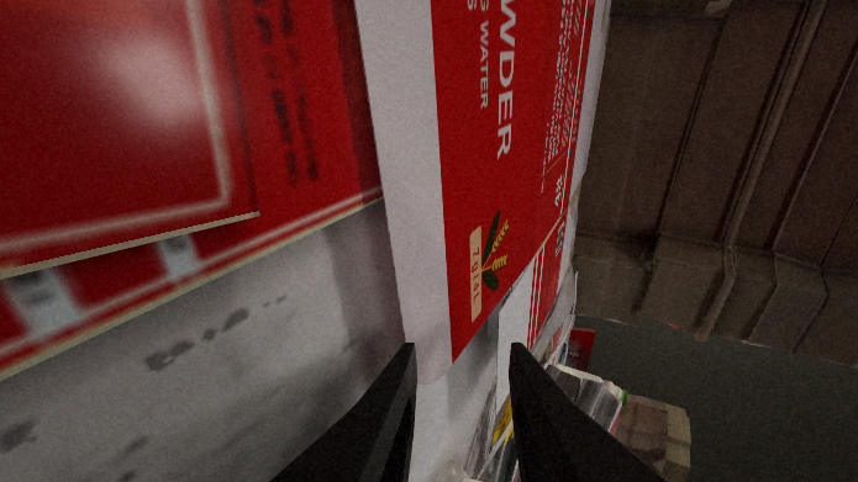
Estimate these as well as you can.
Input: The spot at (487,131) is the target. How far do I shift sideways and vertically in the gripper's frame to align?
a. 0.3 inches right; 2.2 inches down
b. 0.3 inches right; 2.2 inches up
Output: b. 0.3 inches right; 2.2 inches up
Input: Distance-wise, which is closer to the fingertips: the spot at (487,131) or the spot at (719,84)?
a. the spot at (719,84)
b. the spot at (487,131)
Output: b. the spot at (487,131)
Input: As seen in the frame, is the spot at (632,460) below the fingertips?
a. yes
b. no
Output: a. yes
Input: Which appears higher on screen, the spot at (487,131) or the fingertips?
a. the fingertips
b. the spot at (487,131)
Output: b. the spot at (487,131)
